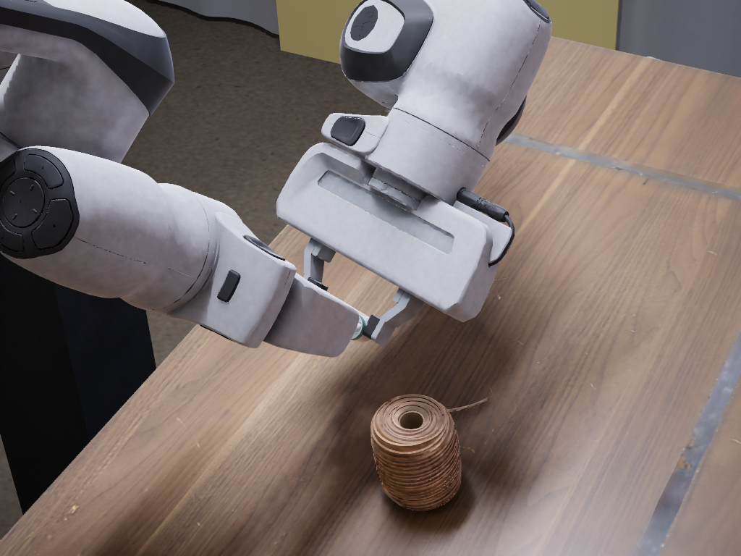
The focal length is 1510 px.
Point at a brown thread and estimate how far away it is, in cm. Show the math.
Pixel: (429, 428)
Edge pixels: (425, 510), (430, 397)
Apparent size = sqrt((430 - 425)^2 + (510 - 397)^2) = 113 px
Real size: about 9.3 cm
Distance = focal length * real size / apparent size = 1510 * 9.3 / 113 = 124.3 cm
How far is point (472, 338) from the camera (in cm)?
137.3
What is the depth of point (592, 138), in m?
1.614
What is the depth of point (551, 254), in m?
1.463
